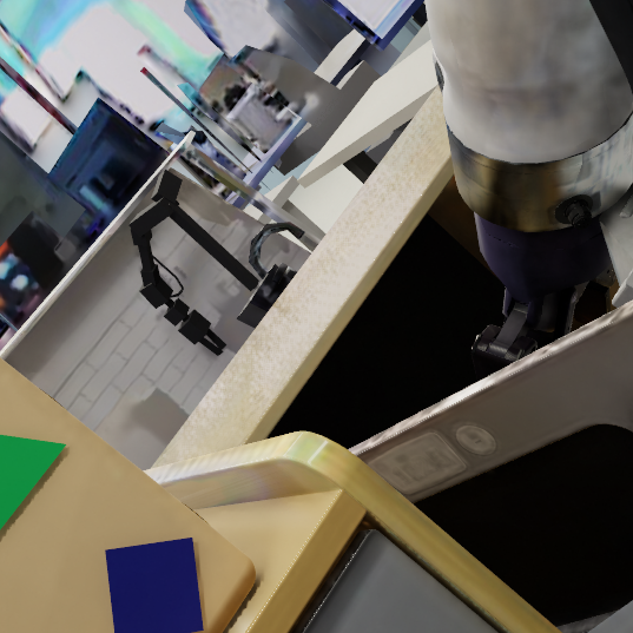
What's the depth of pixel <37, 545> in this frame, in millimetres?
378 mm

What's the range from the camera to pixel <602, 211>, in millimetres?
593 mm

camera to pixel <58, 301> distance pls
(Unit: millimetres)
2602 mm

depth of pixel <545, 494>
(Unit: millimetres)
516 mm

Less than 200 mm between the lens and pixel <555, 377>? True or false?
false

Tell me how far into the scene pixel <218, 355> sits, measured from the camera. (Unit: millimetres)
2519 mm

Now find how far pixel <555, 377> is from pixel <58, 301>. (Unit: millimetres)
2234 mm

